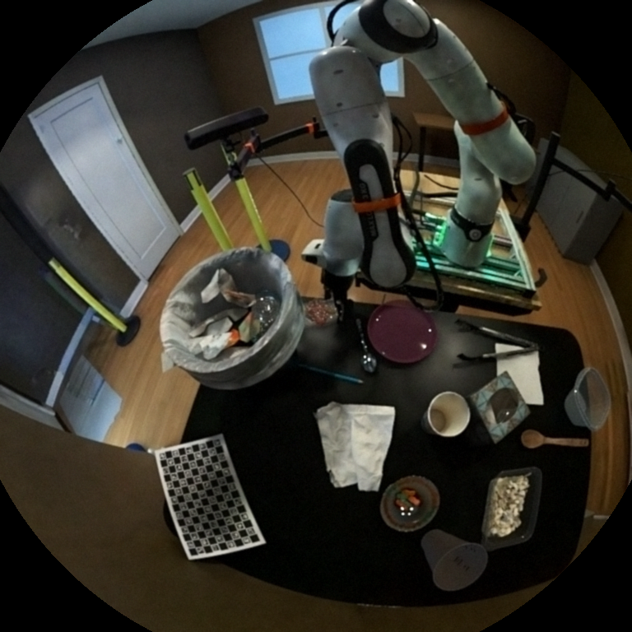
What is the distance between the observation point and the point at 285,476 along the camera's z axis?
0.476 metres

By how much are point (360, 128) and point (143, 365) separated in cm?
203.8

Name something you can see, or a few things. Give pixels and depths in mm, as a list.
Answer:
- paper cup (448, 414): 461 mm
- purple plate (392, 332): 627 mm
- tall grey cup (445, 550): 226 mm
- crumpled white napkin (350, 430): 507 mm
- small shiny bowl (425, 488): 394 mm
- clear plastic container (574, 409): 351 mm

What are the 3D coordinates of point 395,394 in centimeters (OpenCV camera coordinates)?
(18.9, 18.7, 54.4)

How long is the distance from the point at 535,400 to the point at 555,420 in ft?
0.325

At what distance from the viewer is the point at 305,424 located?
0.540 metres

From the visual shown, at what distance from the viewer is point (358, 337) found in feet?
2.101

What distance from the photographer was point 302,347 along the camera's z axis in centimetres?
65.1

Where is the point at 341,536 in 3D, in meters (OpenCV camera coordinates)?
(0.055, 0.483, 0.380)

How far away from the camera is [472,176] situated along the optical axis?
0.416 m

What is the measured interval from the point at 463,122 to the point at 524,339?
602 mm

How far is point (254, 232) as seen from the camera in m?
2.186

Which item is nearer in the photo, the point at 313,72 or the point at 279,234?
the point at 313,72

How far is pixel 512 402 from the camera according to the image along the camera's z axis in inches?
15.47

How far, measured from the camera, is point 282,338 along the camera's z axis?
38.4cm

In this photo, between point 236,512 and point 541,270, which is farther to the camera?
point 541,270

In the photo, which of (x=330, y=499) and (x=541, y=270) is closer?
(x=330, y=499)

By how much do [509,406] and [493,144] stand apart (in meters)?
0.539
